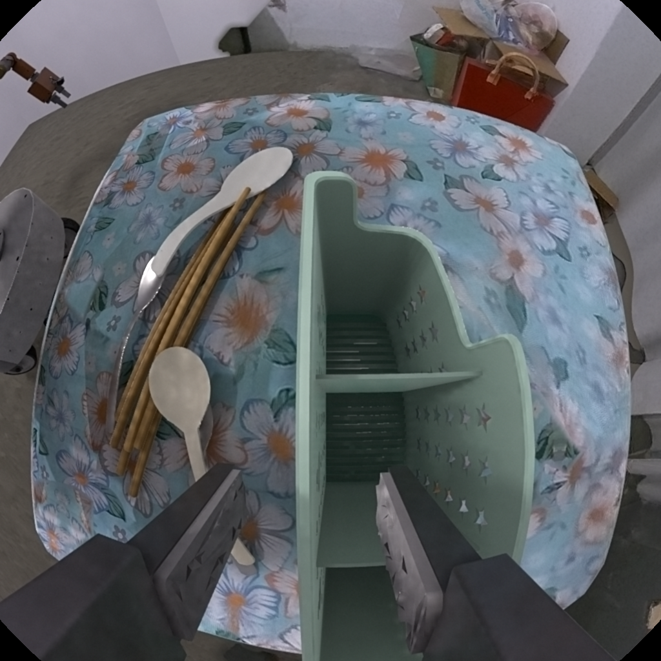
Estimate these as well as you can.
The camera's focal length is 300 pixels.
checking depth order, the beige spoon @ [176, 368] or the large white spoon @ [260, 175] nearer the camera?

the beige spoon

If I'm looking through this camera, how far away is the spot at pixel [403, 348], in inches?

about 7.5 in

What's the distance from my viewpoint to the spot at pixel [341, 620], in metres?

about 0.106 m

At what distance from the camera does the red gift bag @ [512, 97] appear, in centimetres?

about 76.7 cm

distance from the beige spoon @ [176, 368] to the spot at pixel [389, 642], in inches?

about 8.6 in

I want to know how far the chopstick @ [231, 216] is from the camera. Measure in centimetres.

about 23.0 cm

